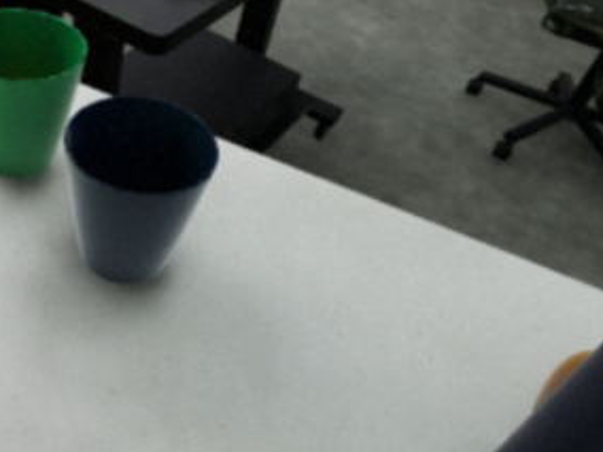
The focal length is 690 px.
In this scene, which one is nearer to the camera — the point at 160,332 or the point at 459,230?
the point at 160,332

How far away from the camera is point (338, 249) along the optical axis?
44.9 cm

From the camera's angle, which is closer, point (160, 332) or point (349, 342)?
point (160, 332)

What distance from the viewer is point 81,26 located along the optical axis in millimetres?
1078

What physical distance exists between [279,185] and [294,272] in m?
0.077

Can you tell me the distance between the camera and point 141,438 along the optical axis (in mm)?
321

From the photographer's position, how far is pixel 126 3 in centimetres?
68.8

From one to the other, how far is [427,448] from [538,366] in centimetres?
9.8

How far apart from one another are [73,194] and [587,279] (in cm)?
180.6

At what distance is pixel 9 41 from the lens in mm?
400

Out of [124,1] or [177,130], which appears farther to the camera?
[124,1]

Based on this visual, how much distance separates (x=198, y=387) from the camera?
34.9cm

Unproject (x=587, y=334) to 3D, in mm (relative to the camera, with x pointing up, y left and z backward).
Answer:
(-62, -164, -461)

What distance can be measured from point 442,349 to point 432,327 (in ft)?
0.046

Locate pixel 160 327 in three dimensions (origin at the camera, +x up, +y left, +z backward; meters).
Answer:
(-0.054, 0.075, -0.366)

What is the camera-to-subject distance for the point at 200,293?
0.391 meters

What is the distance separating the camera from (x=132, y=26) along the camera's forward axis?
66.2cm

